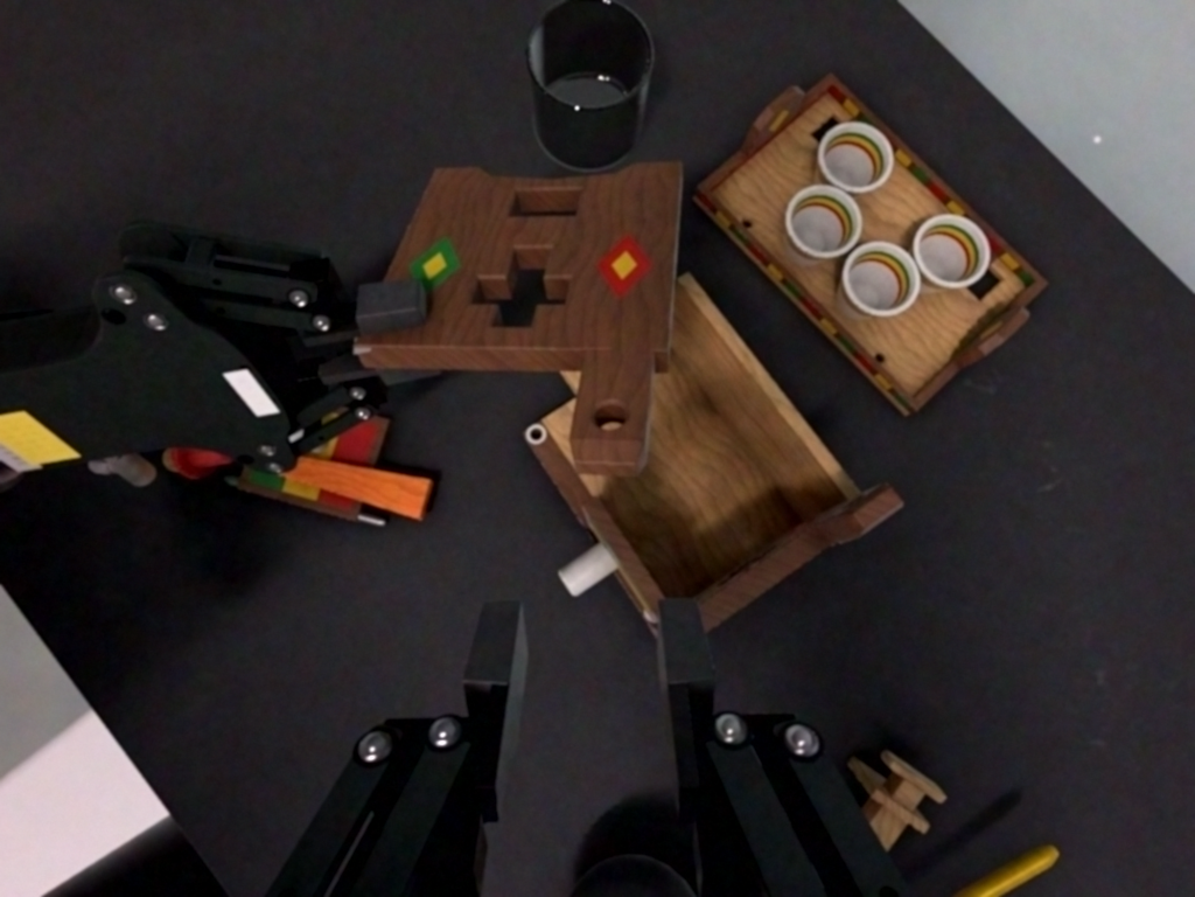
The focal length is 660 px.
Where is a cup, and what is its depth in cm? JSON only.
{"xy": [851, 158], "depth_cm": 36.6}
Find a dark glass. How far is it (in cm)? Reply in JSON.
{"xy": [599, 108], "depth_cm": 32.5}
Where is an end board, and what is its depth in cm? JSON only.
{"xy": [447, 249], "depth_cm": 22.6}
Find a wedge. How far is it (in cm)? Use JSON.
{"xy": [337, 479], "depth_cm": 33.5}
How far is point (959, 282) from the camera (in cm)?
34.3
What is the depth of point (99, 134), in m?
0.376
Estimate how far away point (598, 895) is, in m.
0.280
